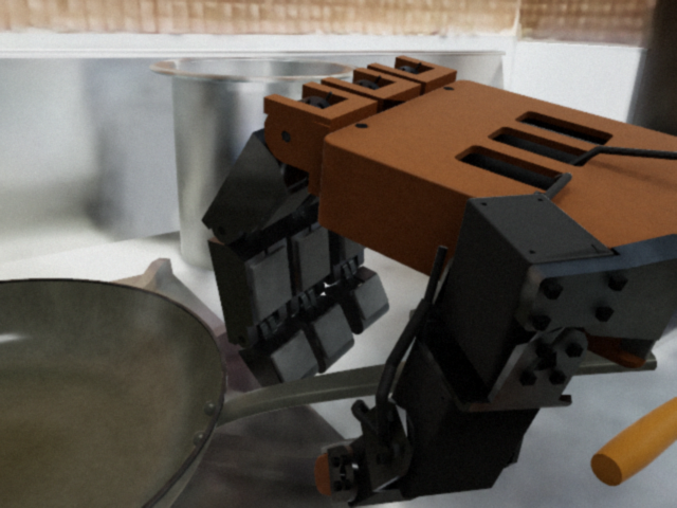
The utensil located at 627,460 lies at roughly 13.1 in from the camera.
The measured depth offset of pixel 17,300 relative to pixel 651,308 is 10.3 in.
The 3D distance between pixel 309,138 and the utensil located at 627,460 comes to 10.8 in.
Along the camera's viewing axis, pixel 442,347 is 6.5 in out.
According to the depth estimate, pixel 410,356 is 6.7 in from the camera.
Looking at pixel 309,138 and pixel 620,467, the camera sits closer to pixel 309,138.
